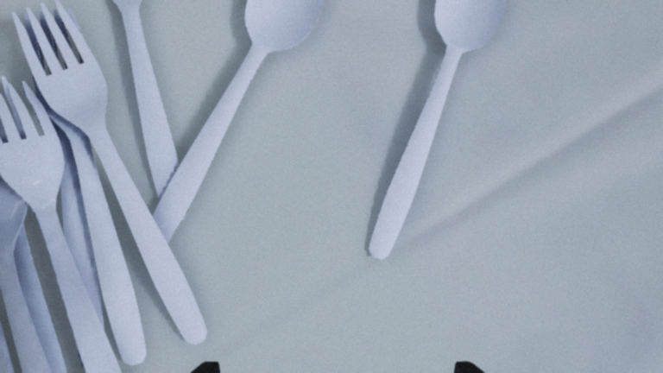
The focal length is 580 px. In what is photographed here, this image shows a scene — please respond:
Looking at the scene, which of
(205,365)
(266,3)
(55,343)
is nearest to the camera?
(205,365)

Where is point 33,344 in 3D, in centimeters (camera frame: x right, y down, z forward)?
(-11.0, 5.8, 21.4)

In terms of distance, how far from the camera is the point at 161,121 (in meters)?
0.242

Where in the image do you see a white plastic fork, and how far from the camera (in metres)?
(150, 109), 0.242 metres

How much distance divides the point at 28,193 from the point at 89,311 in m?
0.050

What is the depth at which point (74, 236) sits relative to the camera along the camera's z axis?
0.230 m

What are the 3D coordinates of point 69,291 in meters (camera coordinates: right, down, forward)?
(-0.101, 0.040, 0.224)

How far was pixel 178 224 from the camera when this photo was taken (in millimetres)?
238

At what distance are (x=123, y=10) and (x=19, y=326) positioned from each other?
0.438 ft

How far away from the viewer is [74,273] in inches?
8.91

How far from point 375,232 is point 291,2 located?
0.110m

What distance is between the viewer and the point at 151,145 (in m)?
0.241

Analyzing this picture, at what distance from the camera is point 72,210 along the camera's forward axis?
0.231 meters

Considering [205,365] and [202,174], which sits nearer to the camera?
[205,365]

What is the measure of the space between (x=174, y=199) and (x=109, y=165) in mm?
29

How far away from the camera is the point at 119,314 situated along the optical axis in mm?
228

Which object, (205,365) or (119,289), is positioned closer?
(205,365)

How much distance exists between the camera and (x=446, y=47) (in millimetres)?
259

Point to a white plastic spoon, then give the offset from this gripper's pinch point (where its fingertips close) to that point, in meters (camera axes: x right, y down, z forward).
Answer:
(468, 27), offset (0.062, -0.113, 0.156)
